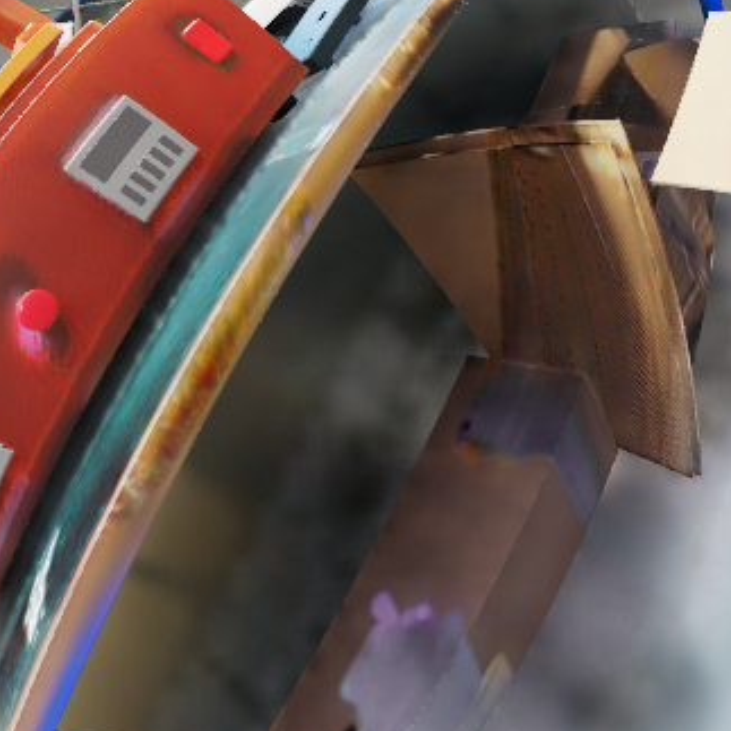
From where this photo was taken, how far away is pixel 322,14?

352 millimeters

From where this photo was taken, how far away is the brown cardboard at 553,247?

536 millimeters

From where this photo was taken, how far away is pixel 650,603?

637 millimeters

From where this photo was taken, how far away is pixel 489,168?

493 millimeters

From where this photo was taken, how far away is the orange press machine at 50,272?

223 millimeters

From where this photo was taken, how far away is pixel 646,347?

561 millimeters

